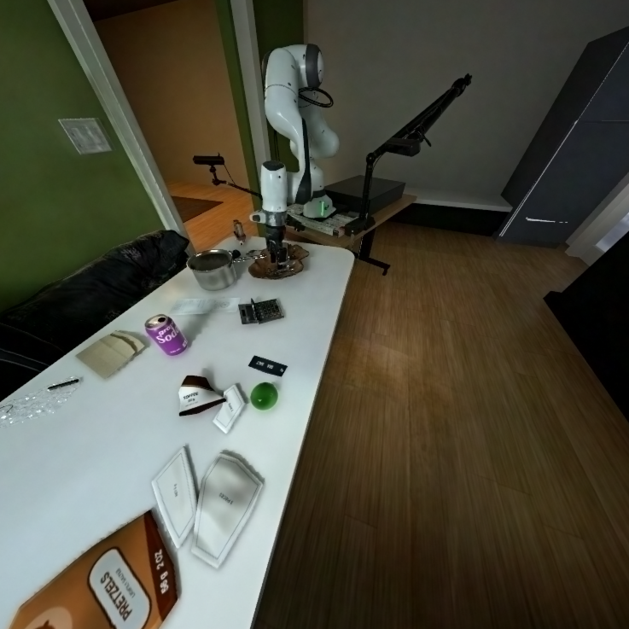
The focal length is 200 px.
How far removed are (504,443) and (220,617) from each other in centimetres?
142.4

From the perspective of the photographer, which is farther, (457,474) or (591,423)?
(591,423)

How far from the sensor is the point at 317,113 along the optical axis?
0.882 meters

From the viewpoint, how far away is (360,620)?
70.2 centimetres

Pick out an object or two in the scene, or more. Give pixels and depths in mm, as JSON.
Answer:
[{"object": "purple soda can", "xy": [165, 337], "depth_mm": 542}, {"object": "small white packet", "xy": [229, 410], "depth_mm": 483}, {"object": "white sachet", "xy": [175, 511], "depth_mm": 359}]

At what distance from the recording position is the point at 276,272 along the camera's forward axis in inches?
34.53

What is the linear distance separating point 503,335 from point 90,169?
2822mm

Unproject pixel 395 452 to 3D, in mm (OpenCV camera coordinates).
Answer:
(415, 717, 1058)

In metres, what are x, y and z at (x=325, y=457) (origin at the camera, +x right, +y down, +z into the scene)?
(0.052, 0.731, 1.039)

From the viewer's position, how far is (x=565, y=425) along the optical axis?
3.834ft

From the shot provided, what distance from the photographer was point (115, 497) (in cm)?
37.4

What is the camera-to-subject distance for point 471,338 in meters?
1.612

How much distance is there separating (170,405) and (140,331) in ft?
1.085

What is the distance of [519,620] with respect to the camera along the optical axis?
2.341 ft

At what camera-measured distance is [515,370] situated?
1.412 metres

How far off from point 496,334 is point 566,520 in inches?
43.55

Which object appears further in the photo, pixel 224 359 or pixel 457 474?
pixel 457 474

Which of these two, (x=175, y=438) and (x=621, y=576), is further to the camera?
(x=621, y=576)
